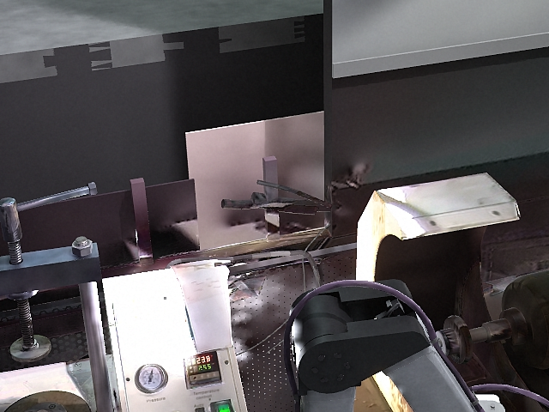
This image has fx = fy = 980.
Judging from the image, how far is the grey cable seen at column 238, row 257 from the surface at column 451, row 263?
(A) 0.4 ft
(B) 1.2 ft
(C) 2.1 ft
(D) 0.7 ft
(B)
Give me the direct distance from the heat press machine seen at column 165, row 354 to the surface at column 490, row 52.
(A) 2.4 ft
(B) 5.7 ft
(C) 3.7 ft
(A)
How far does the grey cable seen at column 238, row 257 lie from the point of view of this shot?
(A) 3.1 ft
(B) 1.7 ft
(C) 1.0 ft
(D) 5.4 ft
(D)
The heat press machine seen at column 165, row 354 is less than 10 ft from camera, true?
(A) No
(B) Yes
(B)
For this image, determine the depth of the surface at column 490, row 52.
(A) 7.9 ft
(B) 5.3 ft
(B)
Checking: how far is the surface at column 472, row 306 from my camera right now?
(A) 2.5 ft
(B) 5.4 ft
(B)
